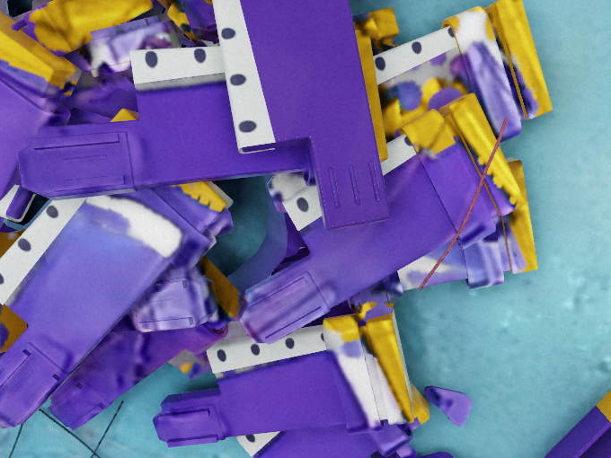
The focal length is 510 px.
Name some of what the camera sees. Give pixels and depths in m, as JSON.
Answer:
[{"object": "purple plastic component", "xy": [314, 96], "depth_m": 0.123}]

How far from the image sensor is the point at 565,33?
0.505 ft

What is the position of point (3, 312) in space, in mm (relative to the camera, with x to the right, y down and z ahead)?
(-87, 24, 151)

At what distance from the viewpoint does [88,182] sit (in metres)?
0.12

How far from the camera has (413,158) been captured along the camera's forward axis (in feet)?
0.46

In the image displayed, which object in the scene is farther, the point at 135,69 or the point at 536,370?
the point at 536,370

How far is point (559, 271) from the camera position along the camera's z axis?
0.16 metres

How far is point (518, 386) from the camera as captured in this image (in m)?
0.17

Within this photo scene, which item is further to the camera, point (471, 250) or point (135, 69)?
point (471, 250)

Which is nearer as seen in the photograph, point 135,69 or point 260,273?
point 135,69

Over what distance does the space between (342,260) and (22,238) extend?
8.4 centimetres

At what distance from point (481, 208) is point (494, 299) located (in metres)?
0.04

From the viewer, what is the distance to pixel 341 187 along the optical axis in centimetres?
12.2

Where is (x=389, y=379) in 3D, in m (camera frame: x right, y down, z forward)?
(0.025, 0.045, 0.152)

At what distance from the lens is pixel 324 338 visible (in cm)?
15.3

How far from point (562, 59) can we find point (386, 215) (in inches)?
3.34

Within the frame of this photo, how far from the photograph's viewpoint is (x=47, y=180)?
119 millimetres

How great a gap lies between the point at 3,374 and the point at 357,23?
135 mm
